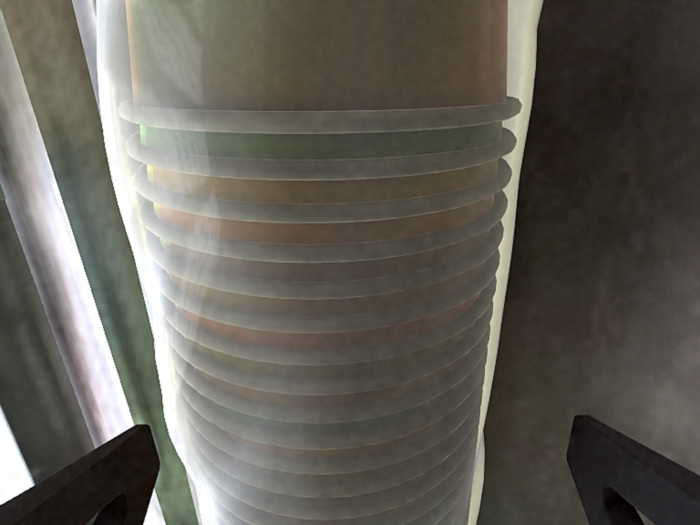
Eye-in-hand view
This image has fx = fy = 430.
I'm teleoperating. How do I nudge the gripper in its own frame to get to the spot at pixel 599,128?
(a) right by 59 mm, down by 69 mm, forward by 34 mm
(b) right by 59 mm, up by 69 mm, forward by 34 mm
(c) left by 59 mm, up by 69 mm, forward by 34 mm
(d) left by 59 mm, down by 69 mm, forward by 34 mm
(b)
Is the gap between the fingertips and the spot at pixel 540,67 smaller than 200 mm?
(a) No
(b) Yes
(b)
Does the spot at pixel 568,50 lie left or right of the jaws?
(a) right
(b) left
(a)
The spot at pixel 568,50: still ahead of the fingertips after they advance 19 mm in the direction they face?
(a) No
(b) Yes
(b)
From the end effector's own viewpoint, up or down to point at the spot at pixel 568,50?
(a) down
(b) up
(b)
